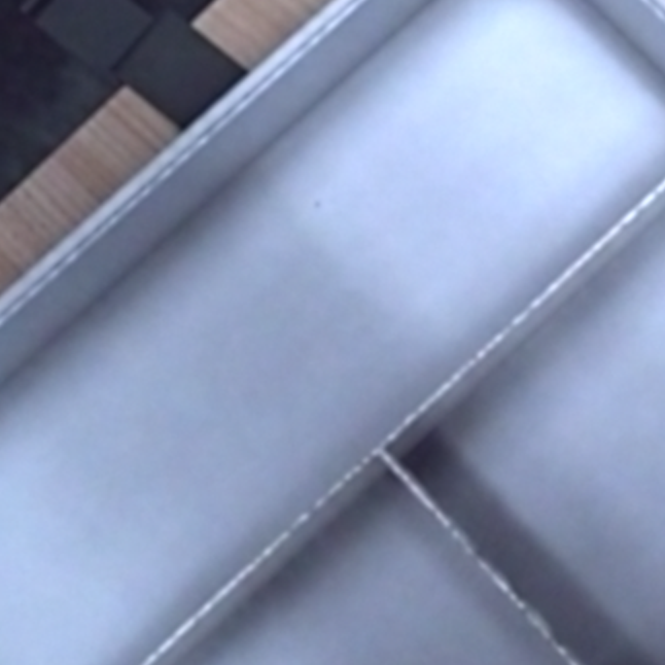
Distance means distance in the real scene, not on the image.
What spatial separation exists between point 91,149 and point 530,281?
10.7cm

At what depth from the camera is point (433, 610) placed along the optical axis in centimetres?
36.3

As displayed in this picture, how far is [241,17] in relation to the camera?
1.303ft

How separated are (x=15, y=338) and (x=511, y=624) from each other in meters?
0.12

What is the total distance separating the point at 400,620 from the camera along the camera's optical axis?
363 millimetres

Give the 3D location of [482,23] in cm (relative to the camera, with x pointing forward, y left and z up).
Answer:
(38.3, -3.4, 7.0)

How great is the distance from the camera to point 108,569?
374mm

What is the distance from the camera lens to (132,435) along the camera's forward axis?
1.241 feet

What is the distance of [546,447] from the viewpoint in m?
0.36

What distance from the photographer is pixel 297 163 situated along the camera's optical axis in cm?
38.3

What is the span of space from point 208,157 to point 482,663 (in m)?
0.12

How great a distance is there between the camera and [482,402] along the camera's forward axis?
0.37 m

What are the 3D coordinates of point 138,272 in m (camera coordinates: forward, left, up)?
(0.384, 0.043, 0.013)

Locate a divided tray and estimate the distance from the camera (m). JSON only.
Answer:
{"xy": [402, 571], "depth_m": 0.365}
